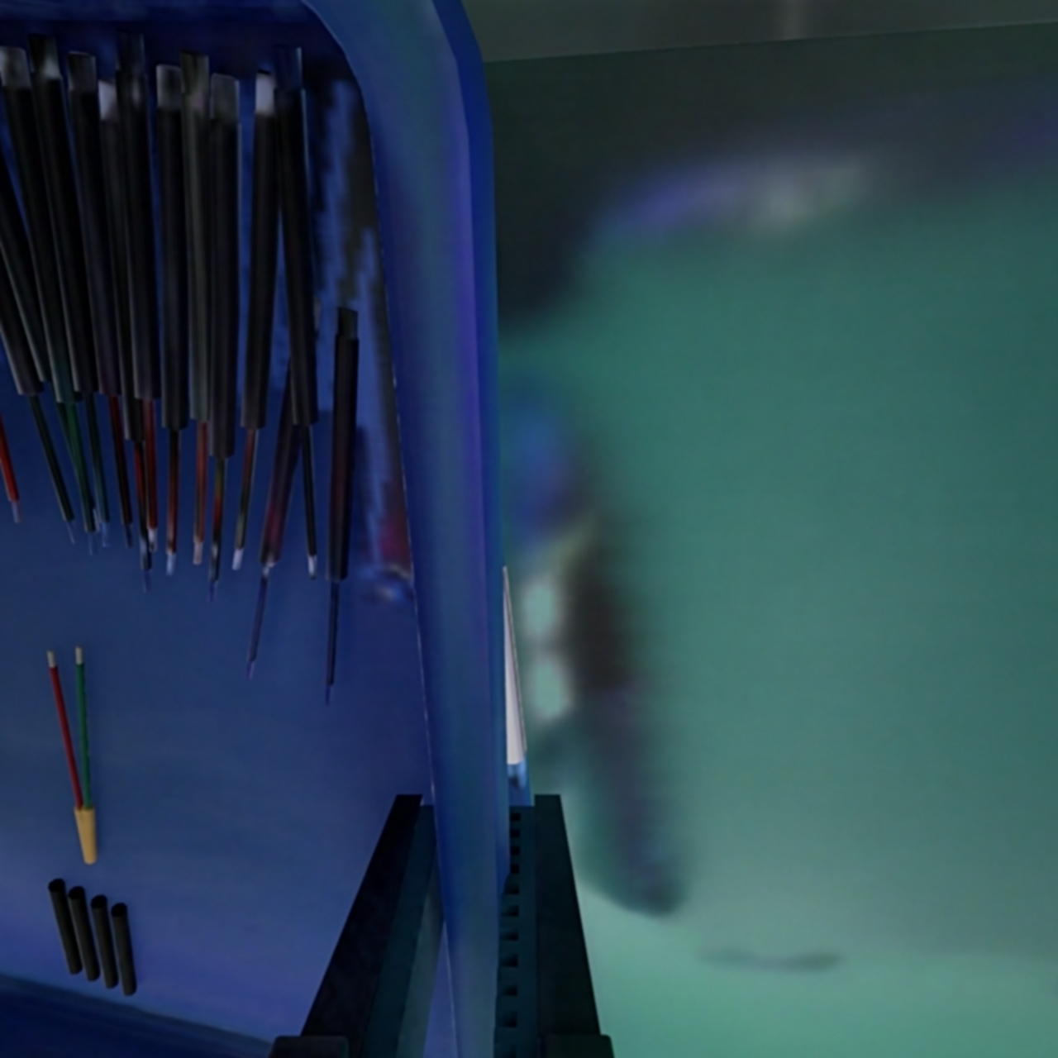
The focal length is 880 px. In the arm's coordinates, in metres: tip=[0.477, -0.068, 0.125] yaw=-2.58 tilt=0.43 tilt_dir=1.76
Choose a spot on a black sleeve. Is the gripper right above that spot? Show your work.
Black sleeve: pixel (89, 952)
Spot straight below the gripper: (560, 526)
Error right in the image ≈ -0.083 m
Error up in the image ≈ -0.062 m
Image right, in the arm's axes = (cos(yaw), sin(yaw)) = (cos(-2.58), sin(-2.58)) = (-0.846, -0.533)
Image up, in the arm's axes = (-sin(yaw), cos(yaw)) = (0.533, -0.846)
Move = error right · image right + error up · image up = -0.083 · (-0.846, -0.533) + (-0.062) · (0.533, -0.846) = (0.037, 0.097) m
Target = tip + move = (0.477, -0.068) + (0.037, 0.097) = (0.514, 0.029) m
Distance to move = √(0.037² + 0.097²) = 0.104 m
Lined up (within 0.02 m)? 0.104 ≥ 0.02, so no
